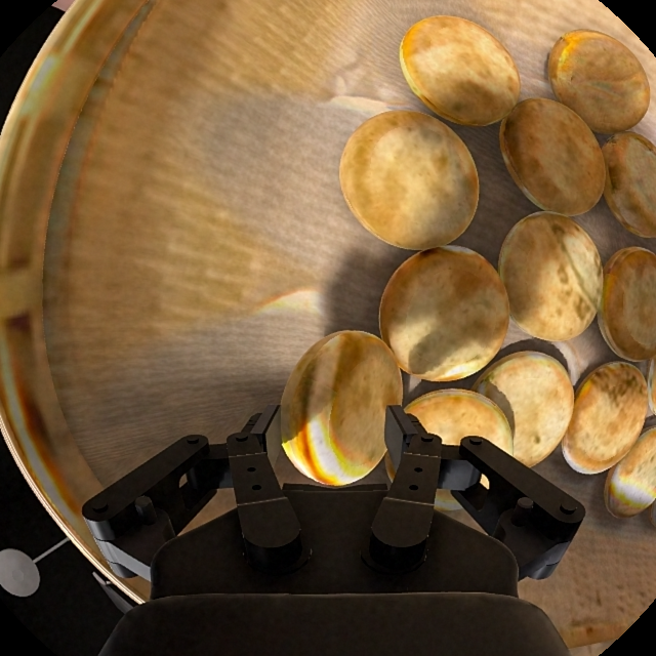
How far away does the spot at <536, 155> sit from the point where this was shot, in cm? ~14.3 cm
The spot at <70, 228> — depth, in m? ~0.084 m
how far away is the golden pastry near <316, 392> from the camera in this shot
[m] ~0.137 m
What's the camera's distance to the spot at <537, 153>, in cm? ~14.3 cm
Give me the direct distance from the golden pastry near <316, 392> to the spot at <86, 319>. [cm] ~11.4 cm
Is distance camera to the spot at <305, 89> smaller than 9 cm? no
